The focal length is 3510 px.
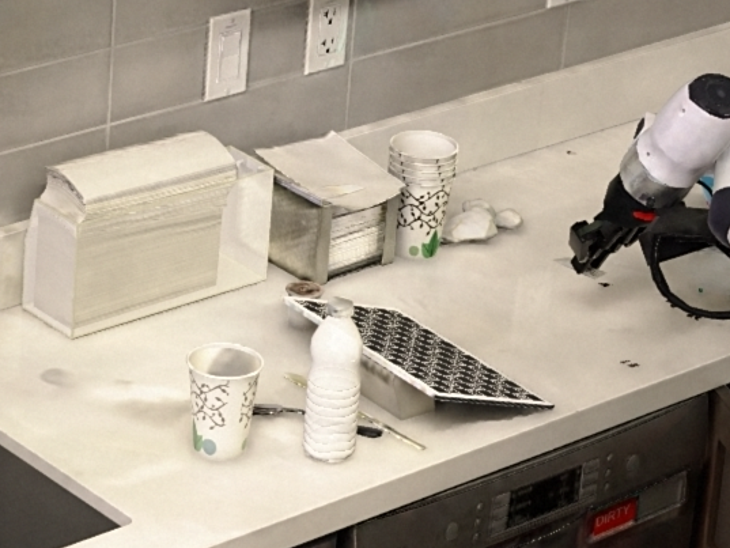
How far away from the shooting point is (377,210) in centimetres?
447.0

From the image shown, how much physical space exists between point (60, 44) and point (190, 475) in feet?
1.95

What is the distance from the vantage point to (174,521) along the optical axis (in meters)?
3.87

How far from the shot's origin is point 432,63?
4691 mm

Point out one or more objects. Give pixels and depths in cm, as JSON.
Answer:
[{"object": "paper cup", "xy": [219, 408], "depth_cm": 396.4}, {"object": "paper towel dispenser", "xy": [97, 274], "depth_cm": 423.3}, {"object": "ribbed bottle", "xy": [337, 414], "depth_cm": 398.1}, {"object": "checkered board", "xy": [412, 356], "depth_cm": 416.8}, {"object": "napkin holder", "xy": [298, 238], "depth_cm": 442.6}]

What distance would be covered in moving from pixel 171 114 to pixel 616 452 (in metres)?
0.70

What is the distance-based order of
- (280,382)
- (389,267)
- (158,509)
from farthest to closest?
(389,267), (280,382), (158,509)

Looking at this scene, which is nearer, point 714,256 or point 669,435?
point 669,435

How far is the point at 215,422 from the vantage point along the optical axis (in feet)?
13.04

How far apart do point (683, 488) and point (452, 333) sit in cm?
34.9

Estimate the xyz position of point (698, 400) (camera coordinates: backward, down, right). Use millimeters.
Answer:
(-4337, 156, 411)

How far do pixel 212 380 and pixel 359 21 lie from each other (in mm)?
781

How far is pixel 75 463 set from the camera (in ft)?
13.04

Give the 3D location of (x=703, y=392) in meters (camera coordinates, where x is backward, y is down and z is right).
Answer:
(-4.338, 0.146, 0.418)

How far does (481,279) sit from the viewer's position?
4486 millimetres

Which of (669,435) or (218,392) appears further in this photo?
(669,435)

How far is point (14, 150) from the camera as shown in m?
4.24

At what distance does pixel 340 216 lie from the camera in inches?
174.43
